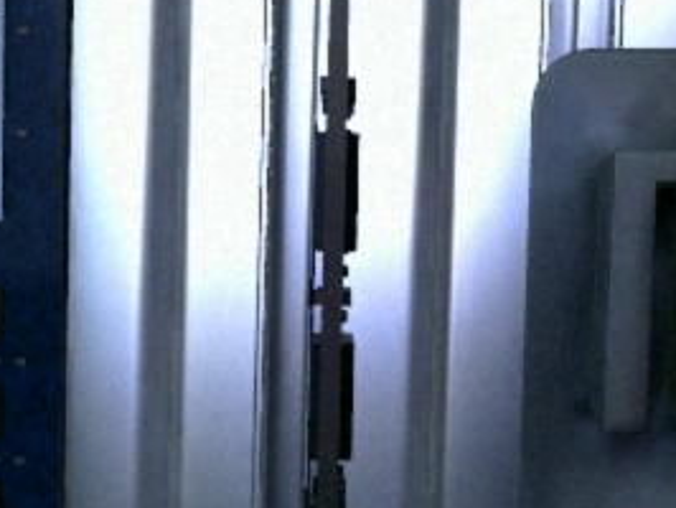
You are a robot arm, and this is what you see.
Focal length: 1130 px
**Question:** Hey, which is nearer the camera, the point at x=298, y=316 or the ram stick located at x=329, y=387?
a) the ram stick located at x=329, y=387
b) the point at x=298, y=316
**Answer:** a

**Question:** What's the distance from my viewpoint to the point at x=247, y=422?
a) 11.9 centimeters
b) 8.4 centimeters
c) 5.9 centimeters
d) 16.9 centimeters
**Answer:** d

**Question:** How far is the point at x=80, y=445 from where the picture was taken?
a) 34.9 centimeters
b) 17.3 centimeters
**Answer:** b

